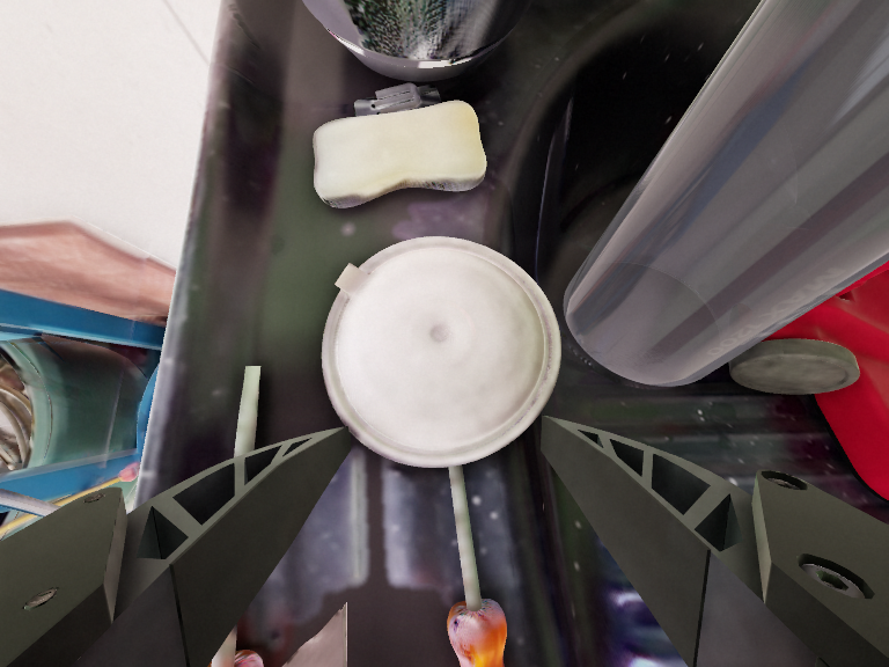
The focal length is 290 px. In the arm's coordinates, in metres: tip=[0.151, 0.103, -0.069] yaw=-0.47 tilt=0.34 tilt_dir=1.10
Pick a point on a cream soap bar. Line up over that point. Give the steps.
Cream soap bar: pixel (432, 156)
Where the gripper would land: (444, 432)
Error right in the picture ≈ -0.003 m
Error up in the picture ≈ 0.132 m
Picture right, in the arm's axes = (cos(yaw), sin(yaw)) = (cos(-0.47), sin(-0.47)) = (0.892, -0.453)
Picture up, in the arm's axes = (-sin(yaw), cos(yaw)) = (0.453, 0.892)
Move = error right × picture right + error up × picture up = -0.003 × (0.892, -0.453) + 0.132 × (0.453, 0.892) = (0.057, 0.119) m
Target = tip + move = (0.151, 0.103) + (0.057, 0.119) = (0.208, 0.222) m
Length of the move = √(0.057² + 0.119²) = 0.132 m
Lined up before the move (within 0.02 m)? 0.132 ≥ 0.02, so no
